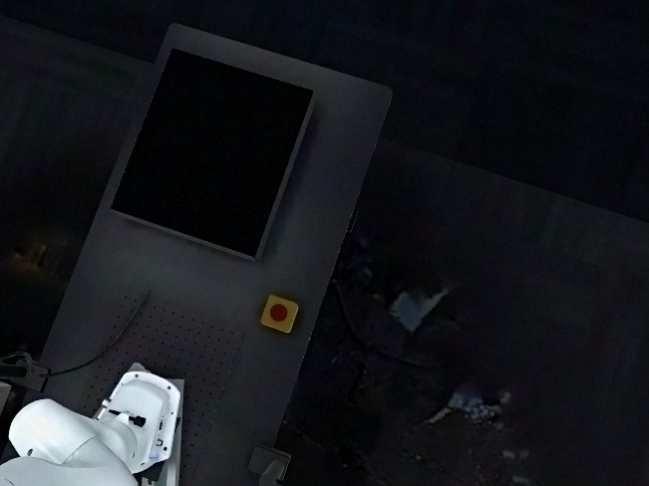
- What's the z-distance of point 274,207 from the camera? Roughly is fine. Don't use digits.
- one hundred fifty-four centimetres
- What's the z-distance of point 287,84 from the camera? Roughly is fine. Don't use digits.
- one hundred fifty-seven centimetres
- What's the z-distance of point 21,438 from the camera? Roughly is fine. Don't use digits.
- one hundred six centimetres
